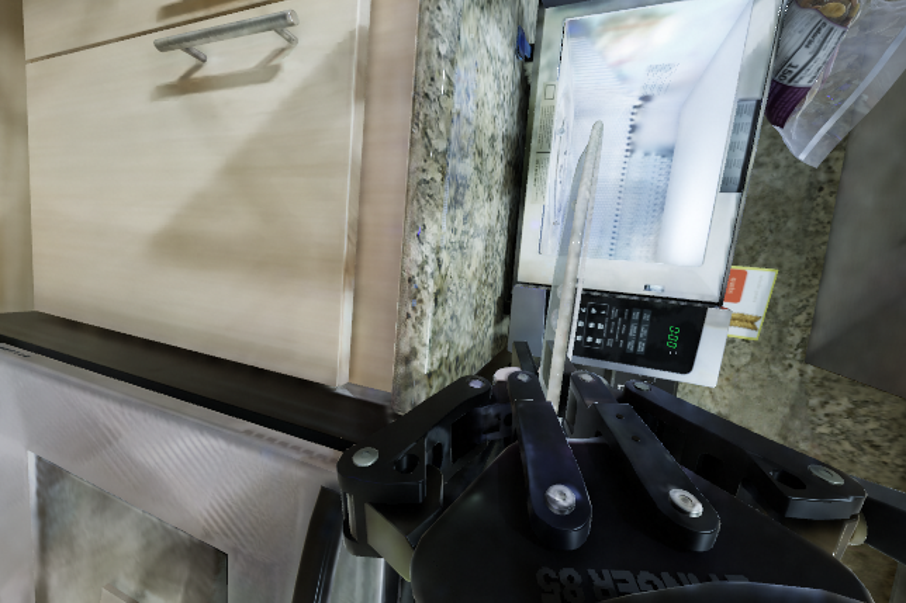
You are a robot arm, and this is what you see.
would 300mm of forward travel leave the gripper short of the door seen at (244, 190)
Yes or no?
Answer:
No
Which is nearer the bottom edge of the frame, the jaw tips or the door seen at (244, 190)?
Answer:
The jaw tips are closer to the bottom edge than the door seen at (244, 190).
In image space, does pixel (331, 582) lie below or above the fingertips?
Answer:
In the camera image, pixel (331, 582) is below the fingertips.
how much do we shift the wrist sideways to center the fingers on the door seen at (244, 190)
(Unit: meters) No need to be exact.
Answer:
Around 0.30m left.
